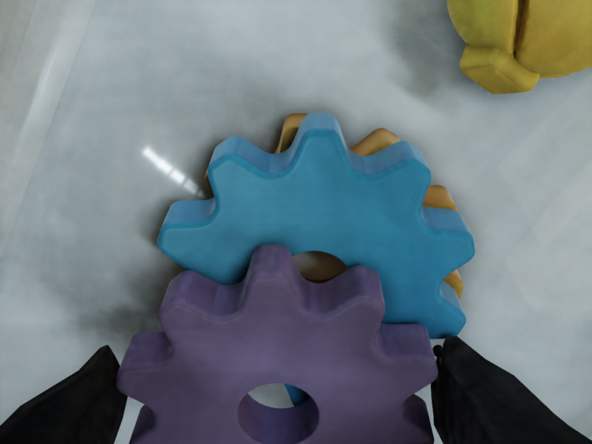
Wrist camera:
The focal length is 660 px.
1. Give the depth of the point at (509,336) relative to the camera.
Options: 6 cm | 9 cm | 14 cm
14 cm
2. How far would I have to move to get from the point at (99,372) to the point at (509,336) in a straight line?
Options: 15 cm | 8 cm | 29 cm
8 cm
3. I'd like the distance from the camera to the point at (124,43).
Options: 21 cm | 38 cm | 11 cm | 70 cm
11 cm
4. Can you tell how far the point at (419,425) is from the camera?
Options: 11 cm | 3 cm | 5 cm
11 cm
